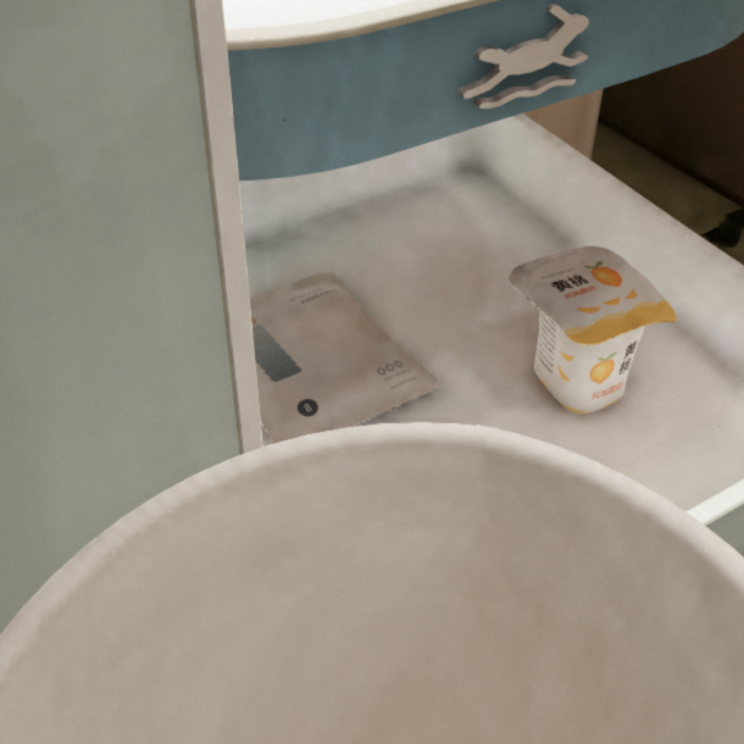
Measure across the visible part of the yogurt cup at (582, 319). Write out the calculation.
Actual size ≈ 7.5 cm
Opposite edges: (525, 262), (629, 367)
Size in the image = √((629 − 525)² + (367 − 262)²) = 148 px
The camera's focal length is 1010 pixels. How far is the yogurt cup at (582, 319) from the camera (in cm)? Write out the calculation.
Depth = focal length × actual size / size in the image = 1010 × 7.5 / 148 = 51.2 cm
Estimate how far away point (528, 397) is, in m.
0.531
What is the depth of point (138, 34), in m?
0.127
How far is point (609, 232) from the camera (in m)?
0.604
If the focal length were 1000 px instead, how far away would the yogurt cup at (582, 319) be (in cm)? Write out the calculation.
Depth = focal length × actual size / size in the image = 1000 × 7.5 / 148 = 50.7 cm
